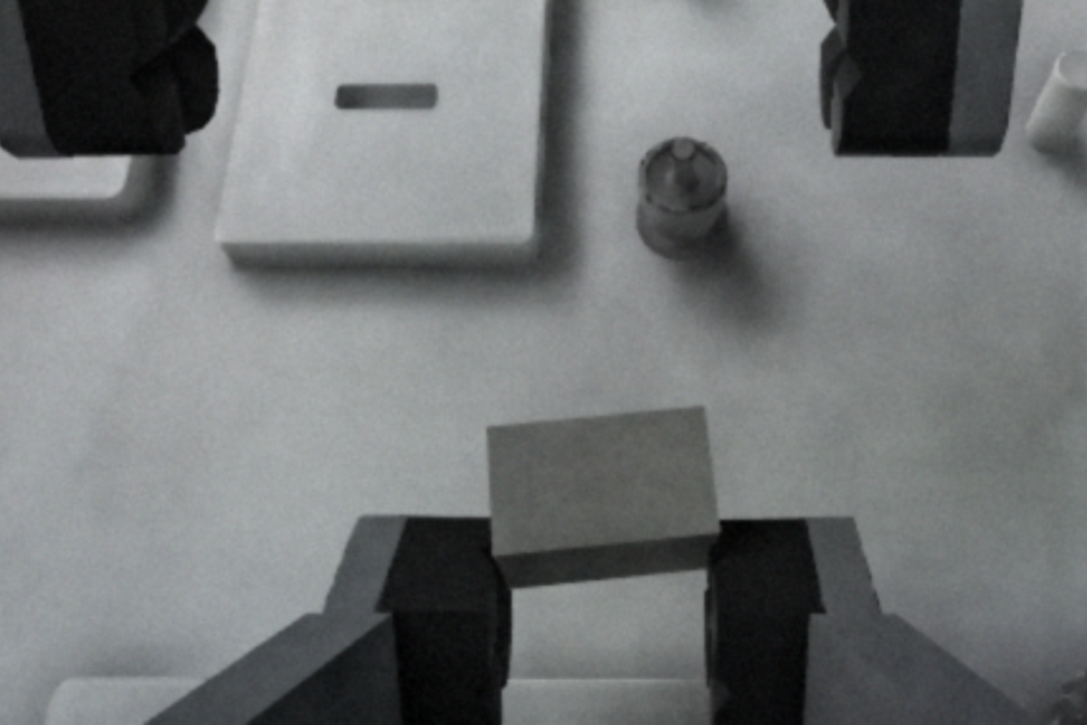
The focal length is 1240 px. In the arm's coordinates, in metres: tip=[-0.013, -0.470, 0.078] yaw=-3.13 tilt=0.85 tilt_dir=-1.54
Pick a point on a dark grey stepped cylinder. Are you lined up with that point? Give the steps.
Dark grey stepped cylinder: at (665, 219)
Where the gripper would land if lowered vertically: (623, 642)
Offset right in the image ≈ 0.007 m
Offset up in the image ≈ 0.059 m
Image right, in the arm's axes = (cos(yaw), sin(yaw)) = (cos(-3.13), sin(-3.13)) = (-1.000, -0.012)
Image up, in the arm's axes = (-sin(yaw), cos(yaw)) = (0.012, -1.000)
Move = offset right · image right + offset up · image up = 0.007 · (-1.000, -0.012) + 0.059 · (0.012, -1.000) = (-0.006, -0.059) m
Goal = tip + move = (-0.013, -0.470) + (-0.006, -0.059) = (-0.019, -0.529) m
Distance to move = √((-0.006)² + (-0.059)²) = 0.059 m
Lined up (within 0.02 m)? 0.059 ≥ 0.02, so no
